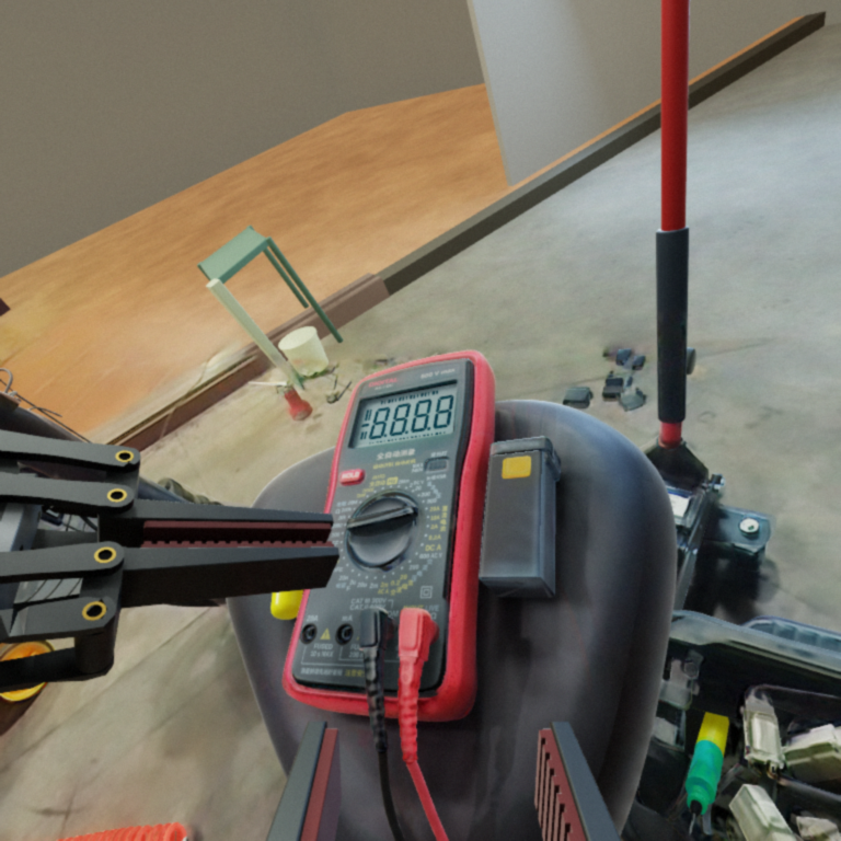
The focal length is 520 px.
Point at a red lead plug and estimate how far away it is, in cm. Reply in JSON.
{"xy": [426, 633], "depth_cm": 19.8}
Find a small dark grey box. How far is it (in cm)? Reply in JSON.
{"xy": [528, 472], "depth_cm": 23.4}
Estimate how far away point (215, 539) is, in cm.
19.9
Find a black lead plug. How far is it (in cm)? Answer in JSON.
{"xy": [372, 635], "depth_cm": 20.2}
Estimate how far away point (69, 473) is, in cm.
65.4
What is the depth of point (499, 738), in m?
0.202
